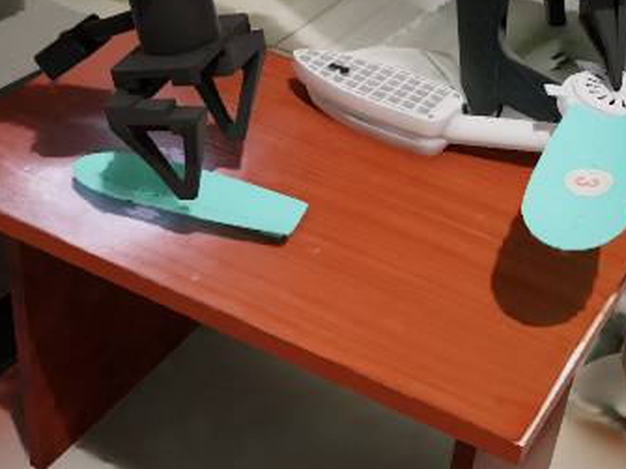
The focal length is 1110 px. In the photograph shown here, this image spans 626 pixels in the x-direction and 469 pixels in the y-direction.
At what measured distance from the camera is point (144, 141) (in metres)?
0.769

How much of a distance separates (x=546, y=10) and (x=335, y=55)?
97.3 centimetres

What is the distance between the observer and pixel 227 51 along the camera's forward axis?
77.4 centimetres

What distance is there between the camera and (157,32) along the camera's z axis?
751 millimetres

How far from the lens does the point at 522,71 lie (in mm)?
1418

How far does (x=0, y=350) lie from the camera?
106.8cm

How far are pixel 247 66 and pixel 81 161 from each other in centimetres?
15.4

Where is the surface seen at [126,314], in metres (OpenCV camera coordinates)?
(-0.178, 0.076, 1.086)

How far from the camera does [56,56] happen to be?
31.39 inches

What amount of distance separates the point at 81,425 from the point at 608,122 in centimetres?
58.2

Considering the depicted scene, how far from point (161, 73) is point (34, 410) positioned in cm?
40.6

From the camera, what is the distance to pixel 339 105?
951mm

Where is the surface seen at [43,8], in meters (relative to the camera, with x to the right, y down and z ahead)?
(-0.327, -0.276, 1.365)

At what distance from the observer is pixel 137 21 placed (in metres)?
0.758

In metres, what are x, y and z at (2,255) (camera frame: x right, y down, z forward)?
(-0.279, 0.017, 1.031)

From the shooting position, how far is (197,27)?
2.472 feet
